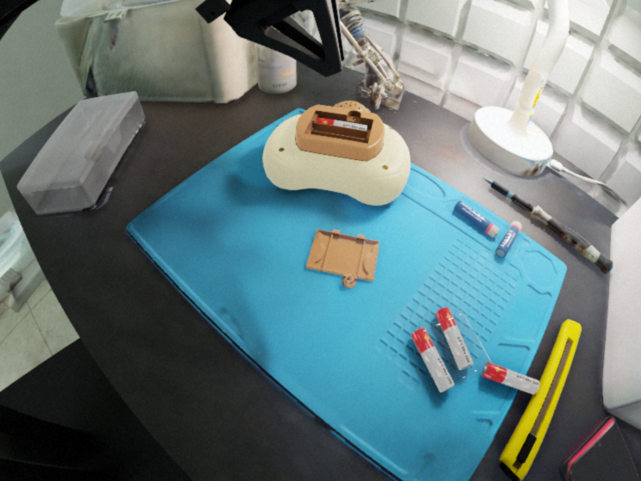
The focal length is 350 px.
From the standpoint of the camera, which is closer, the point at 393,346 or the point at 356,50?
the point at 393,346

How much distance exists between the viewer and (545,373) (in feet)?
0.631

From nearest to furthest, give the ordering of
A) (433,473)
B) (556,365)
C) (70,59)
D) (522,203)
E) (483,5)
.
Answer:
(433,473) < (556,365) < (522,203) < (483,5) < (70,59)

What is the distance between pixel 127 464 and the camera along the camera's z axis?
0.511 m

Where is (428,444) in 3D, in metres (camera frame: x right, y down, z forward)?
(0.065, 0.121, 0.174)

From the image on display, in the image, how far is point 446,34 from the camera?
37.5cm

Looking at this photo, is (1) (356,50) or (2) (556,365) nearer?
(2) (556,365)

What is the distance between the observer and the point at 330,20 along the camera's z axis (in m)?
0.192

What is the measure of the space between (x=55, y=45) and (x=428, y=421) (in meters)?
1.910

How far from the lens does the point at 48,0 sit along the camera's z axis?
3.083 feet

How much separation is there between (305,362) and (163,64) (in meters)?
0.369

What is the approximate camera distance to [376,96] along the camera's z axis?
1.156 ft

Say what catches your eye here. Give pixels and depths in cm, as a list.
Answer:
- red white battery [524,383]: 18.6 cm
- white desk lamp [520,157]: 30.8 cm
- clear plastic storage box [51,177]: 25.5 cm
- yellow utility knife [530,430]: 16.7 cm

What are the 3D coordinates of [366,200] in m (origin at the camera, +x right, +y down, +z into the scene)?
(0.037, -0.032, 0.276)

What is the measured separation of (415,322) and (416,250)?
0.061 metres

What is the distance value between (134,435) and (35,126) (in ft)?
5.174

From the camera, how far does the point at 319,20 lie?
191 millimetres

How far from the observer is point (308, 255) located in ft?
0.836
